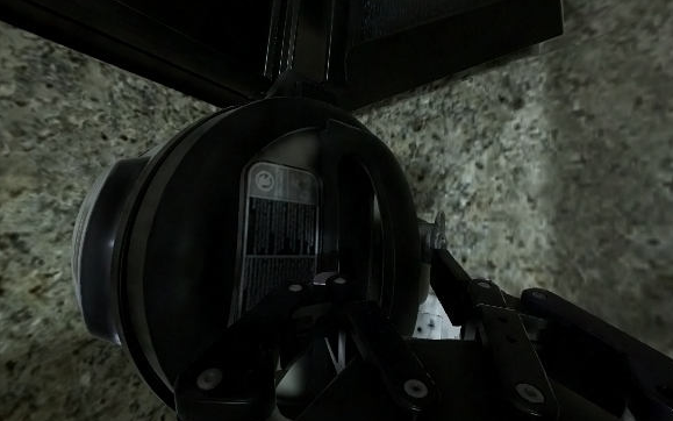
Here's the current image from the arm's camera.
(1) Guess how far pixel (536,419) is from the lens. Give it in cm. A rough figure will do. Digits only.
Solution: 6
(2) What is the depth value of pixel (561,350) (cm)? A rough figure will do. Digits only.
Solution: 11
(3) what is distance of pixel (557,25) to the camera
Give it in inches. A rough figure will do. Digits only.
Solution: 9
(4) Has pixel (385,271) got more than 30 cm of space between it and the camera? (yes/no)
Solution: No
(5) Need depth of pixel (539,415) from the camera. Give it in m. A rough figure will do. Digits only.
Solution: 0.06
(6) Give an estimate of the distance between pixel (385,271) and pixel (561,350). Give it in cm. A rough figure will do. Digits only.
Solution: 8
